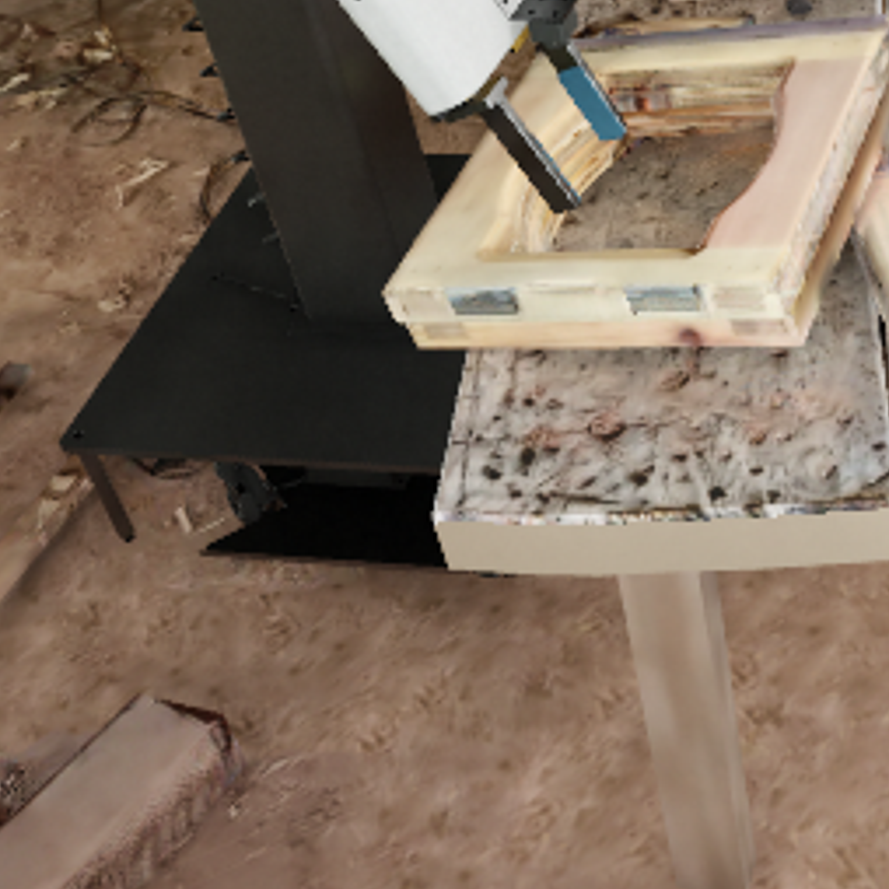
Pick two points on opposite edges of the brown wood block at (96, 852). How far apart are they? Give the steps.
Physical size ~ 14.4 cm
Edges: (35, 791), (132, 888)
Apparent size = sqrt((132 - 35)**2 + (888 - 791)**2) = 137 px
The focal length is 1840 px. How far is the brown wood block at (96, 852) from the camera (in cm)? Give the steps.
Distance from the camera = focal length * physical size / apparent size = 1840 * 14.4 / 137 = 193.4 cm
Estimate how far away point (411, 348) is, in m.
2.064
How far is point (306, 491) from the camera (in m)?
2.140
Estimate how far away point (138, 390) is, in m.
2.076
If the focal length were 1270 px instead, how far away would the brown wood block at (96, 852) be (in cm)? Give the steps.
Distance from the camera = focal length * physical size / apparent size = 1270 * 14.4 / 137 = 133.5 cm
